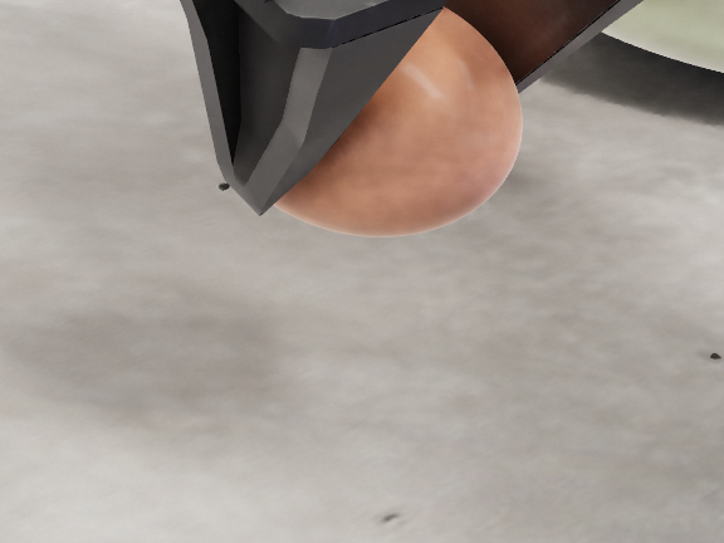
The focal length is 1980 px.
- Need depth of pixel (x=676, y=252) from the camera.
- 14.9 inches
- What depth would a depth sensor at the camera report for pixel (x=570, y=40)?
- 12.8 inches
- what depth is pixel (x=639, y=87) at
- 17.7 inches
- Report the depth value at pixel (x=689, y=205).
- 15.5 inches
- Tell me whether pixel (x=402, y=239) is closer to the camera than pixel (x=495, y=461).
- No
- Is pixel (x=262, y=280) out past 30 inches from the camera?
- No
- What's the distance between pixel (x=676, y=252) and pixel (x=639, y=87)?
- 3.2 inches
